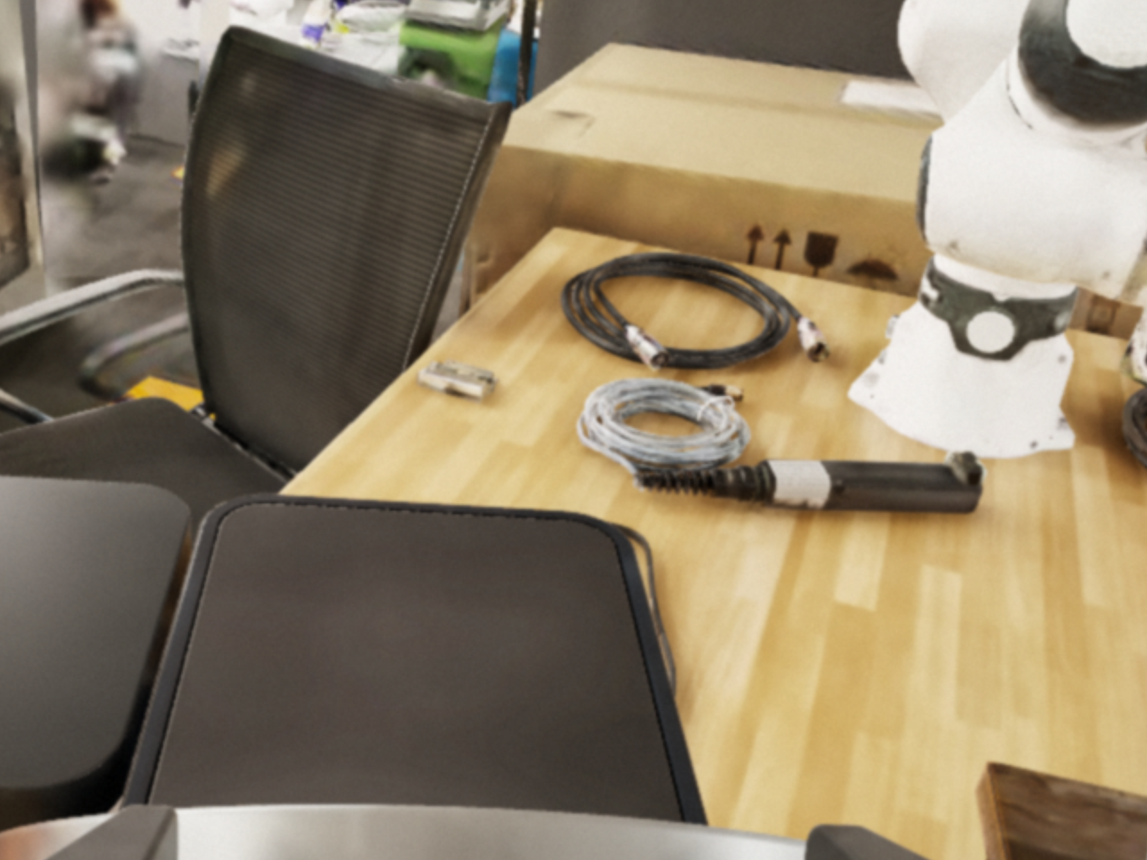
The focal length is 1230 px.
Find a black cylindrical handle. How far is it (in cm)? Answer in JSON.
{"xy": [956, 482], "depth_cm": 94.5}
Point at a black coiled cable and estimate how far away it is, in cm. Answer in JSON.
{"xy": [656, 359], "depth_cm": 115.5}
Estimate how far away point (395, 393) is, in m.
1.087
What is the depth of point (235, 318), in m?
1.458
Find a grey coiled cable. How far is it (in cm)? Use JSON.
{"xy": [646, 447], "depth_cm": 97.5}
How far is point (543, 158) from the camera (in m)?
1.517
